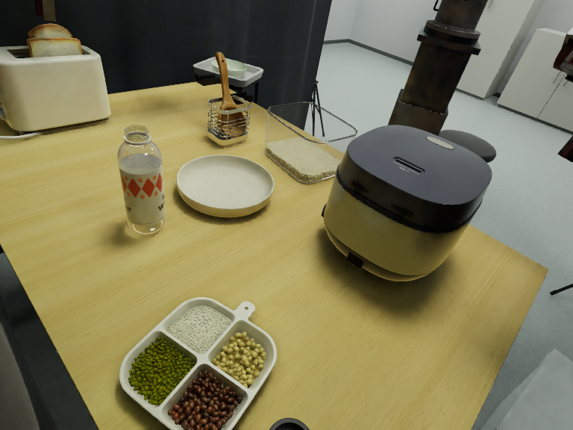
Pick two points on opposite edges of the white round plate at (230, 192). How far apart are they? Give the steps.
Actual size ~ 20.9 cm
Edge pixels: (177, 185), (274, 185)
Size in pixels = 274 - 177 = 97 px
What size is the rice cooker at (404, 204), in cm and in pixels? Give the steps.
Actual size ~ 22.3 cm
Edge pixels: (335, 174), (463, 230)
Size in pixels = sqrt((463 - 335)**2 + (230 - 174)**2) = 140 px
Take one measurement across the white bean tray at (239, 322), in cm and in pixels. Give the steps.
Actual size ~ 18.6 cm
Edge pixels: (156, 418), (253, 305)
Size in pixels = sqrt((253 - 156)**2 + (418 - 305)**2) = 149 px
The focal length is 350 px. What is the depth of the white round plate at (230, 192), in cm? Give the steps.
Depth = focal length * actual size / size in pixels = 350 * 20.9 / 97 = 75.4 cm
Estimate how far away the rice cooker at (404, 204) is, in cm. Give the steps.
Depth = focal length * actual size / size in pixels = 350 * 22.3 / 140 = 55.8 cm
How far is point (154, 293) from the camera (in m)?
0.54
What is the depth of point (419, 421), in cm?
45.3
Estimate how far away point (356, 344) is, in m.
0.53
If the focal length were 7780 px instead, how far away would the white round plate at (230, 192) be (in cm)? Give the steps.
Depth = focal length * actual size / size in pixels = 7780 * 20.9 / 97 = 1676.3 cm
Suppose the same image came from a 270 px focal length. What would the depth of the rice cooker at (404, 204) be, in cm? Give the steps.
Depth = focal length * actual size / size in pixels = 270 * 22.3 / 140 = 43.0 cm
